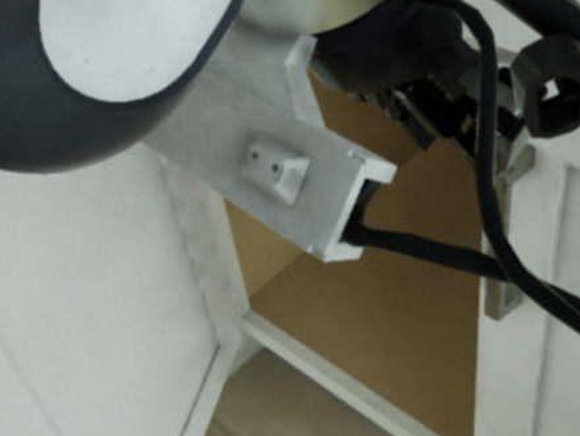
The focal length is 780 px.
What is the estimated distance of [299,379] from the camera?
114.2 cm

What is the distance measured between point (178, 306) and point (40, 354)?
0.841 feet

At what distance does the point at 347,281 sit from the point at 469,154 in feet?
2.330

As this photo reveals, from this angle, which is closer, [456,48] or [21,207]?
[456,48]

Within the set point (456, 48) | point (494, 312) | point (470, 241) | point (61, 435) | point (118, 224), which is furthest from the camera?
point (470, 241)

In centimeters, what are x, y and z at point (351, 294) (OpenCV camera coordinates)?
(8.4, 10.4, 106.3)

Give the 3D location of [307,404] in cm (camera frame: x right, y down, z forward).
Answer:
(2.5, 26.3, 110.9)

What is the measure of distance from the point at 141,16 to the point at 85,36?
1.4 cm

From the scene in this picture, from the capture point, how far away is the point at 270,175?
0.256m

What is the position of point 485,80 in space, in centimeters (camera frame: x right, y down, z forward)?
(6.2, -4.3, 24.4)

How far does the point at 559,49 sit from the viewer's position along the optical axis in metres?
0.083

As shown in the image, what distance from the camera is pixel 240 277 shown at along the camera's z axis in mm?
1022

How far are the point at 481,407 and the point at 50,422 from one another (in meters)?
0.378

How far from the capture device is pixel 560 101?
9.3cm

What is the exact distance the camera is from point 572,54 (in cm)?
8.3

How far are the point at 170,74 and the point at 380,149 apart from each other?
100.7 cm

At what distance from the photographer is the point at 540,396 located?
65.2 cm

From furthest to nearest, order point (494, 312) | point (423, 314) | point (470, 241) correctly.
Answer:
1. point (470, 241)
2. point (423, 314)
3. point (494, 312)

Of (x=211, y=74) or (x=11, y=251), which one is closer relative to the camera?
(x=211, y=74)

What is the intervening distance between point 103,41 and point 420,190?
105.7cm

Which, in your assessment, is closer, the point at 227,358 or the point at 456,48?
the point at 456,48

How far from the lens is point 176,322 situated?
0.877 meters

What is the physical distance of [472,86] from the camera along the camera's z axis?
12.85 inches
